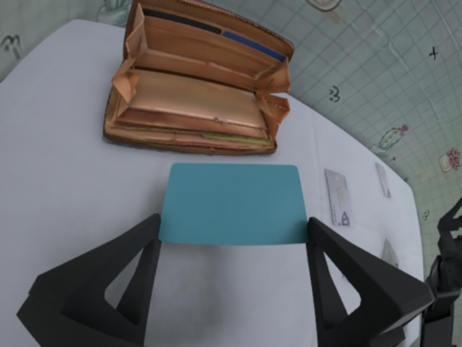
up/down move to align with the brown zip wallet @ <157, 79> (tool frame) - 3 inches up
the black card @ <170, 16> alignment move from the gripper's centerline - 2 inches to the left / 5 inches up
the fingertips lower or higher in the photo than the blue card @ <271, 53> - lower
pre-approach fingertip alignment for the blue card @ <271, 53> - 2 inches to the right / 4 inches up
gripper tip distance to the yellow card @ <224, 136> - 5 inches
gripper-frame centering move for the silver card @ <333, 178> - 6 inches to the right / 3 inches down
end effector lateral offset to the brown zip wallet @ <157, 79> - 3 inches to the left
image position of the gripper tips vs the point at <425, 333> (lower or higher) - higher
